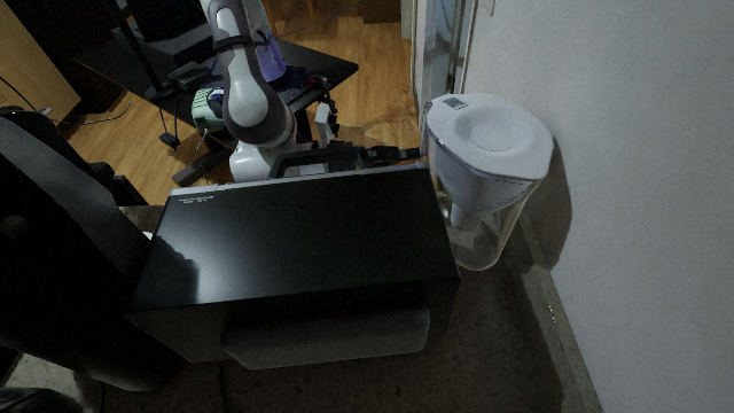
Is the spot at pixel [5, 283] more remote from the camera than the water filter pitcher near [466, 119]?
Nope

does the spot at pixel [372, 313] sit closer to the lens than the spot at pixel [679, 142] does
Nope

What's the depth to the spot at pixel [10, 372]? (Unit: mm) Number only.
568

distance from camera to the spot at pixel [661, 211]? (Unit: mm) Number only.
301

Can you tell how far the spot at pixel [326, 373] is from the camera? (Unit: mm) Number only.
535

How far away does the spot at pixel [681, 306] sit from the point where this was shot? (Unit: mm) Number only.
285

